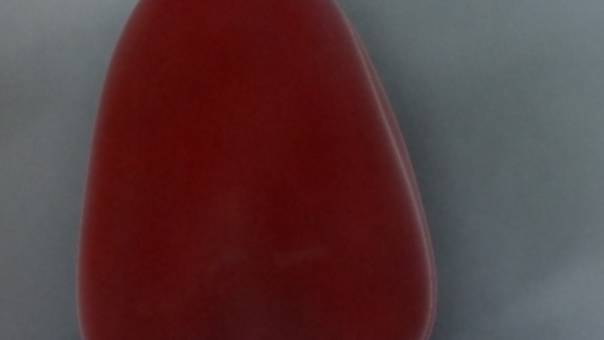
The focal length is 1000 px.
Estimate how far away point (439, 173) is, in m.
0.20
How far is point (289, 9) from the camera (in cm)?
16.7
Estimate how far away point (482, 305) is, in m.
0.19
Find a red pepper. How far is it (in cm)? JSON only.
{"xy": [223, 256], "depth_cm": 14.7}
